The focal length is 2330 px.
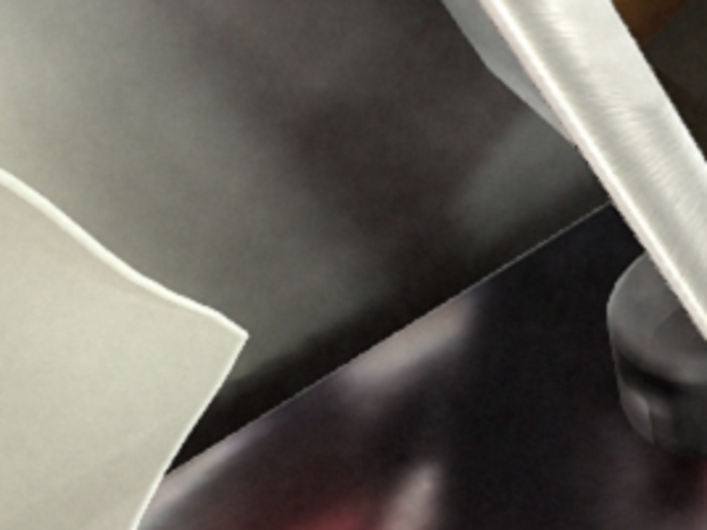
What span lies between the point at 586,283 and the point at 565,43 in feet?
0.465

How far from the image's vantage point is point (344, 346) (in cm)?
41.6

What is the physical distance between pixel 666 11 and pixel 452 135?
43 millimetres

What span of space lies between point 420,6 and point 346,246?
45mm

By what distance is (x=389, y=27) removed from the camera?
0.385 m

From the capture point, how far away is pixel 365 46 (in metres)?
0.384

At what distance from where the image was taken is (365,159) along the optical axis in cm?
39.7

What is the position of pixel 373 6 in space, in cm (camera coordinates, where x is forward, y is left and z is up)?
(38.1, -0.3, 4.2)

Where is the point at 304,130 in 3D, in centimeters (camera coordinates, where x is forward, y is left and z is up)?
(38.6, 0.8, 2.2)

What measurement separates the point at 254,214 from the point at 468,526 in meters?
0.065

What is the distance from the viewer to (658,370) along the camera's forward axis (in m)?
0.355

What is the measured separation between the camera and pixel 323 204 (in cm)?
39.6

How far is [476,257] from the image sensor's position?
1.390 feet

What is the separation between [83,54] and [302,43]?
39mm

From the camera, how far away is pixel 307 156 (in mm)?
389

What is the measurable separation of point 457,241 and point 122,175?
0.244 feet

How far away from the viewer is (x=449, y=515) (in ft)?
1.204

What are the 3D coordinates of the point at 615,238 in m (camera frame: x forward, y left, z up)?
(0.407, -0.046, 0.005)
